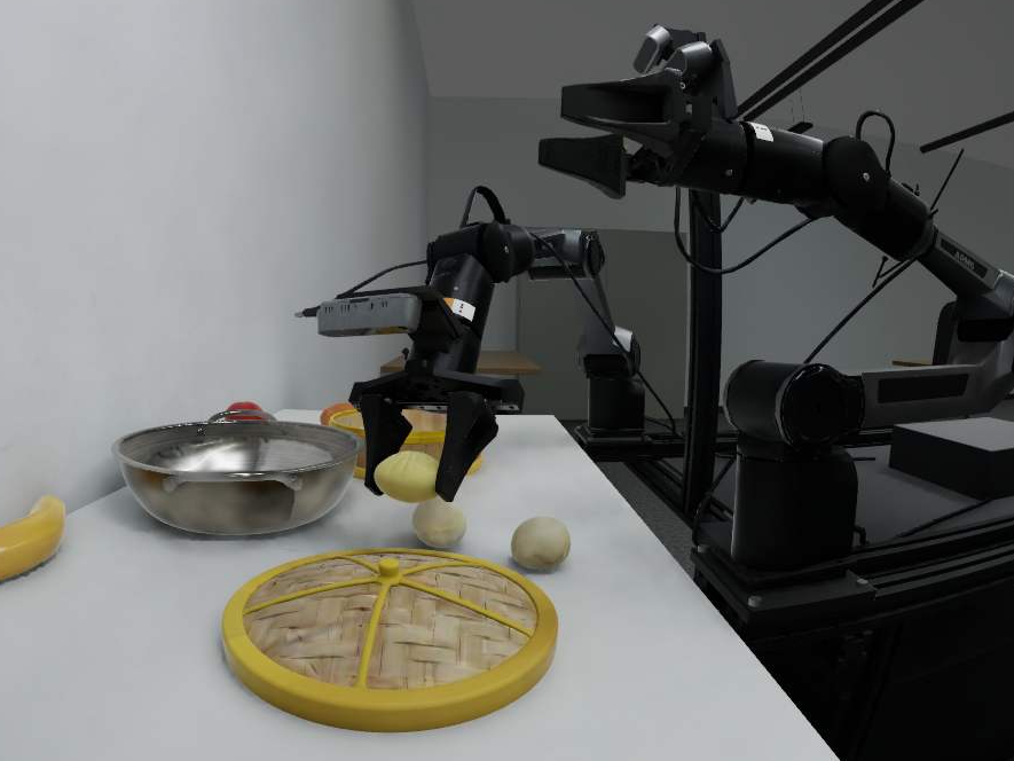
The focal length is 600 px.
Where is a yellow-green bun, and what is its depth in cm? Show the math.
Position in the image: (409, 480)
Opposite edges: (374, 476), (436, 476)
Size in the image = 436 − 374 = 62 px
Real size ≈ 4.5 cm
Depth = focal length × real size ÷ size in the image = 600 × 4.5 ÷ 62 = 43.5 cm
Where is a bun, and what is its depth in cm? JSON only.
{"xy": [553, 547], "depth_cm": 45.6}
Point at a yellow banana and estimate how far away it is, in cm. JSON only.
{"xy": [20, 548], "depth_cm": 36.3}
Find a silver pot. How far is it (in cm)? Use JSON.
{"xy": [259, 473], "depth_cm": 46.4}
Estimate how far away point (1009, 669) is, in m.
0.478
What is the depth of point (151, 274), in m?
0.729
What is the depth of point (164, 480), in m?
0.483
